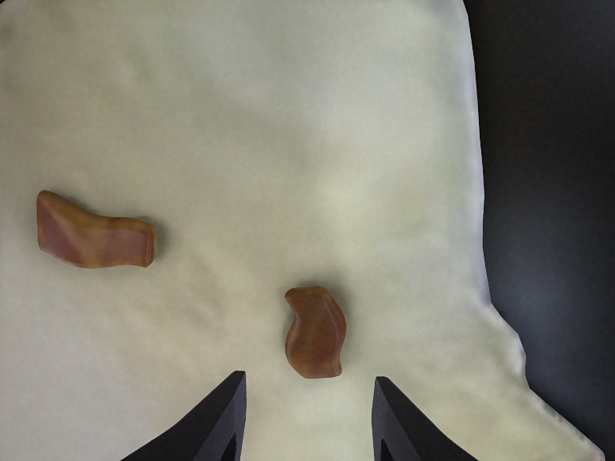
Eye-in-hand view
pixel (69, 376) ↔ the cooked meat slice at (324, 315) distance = 8.5 centimeters.
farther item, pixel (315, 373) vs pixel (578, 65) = Pixel (315, 373).
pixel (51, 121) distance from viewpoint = 10.6 centimeters.
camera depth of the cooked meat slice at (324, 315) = 11.7 centimeters.
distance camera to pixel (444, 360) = 12.9 centimeters.
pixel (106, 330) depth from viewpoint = 12.8 centimeters.
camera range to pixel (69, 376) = 13.5 centimeters.
